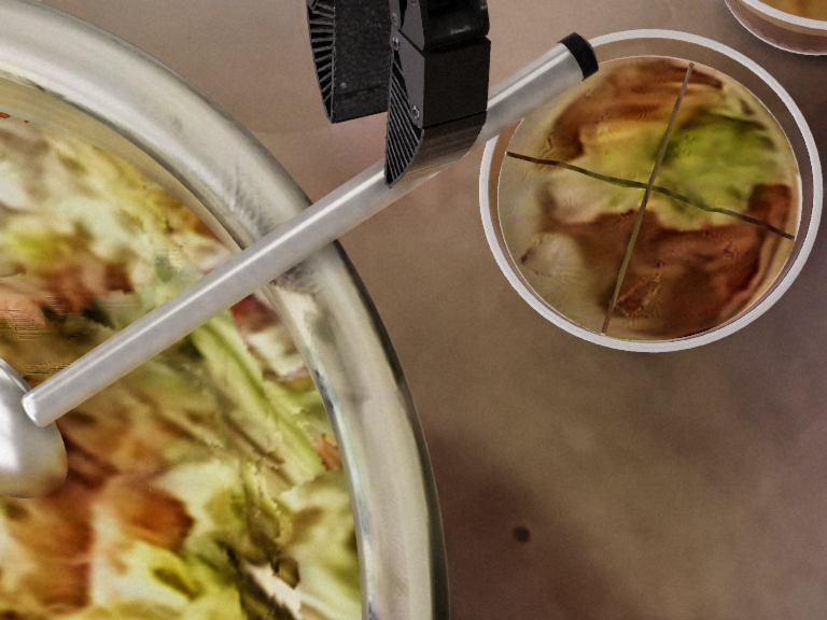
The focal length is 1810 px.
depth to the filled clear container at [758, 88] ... 791 mm
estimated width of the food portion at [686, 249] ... 55 mm
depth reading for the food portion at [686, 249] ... 776 mm
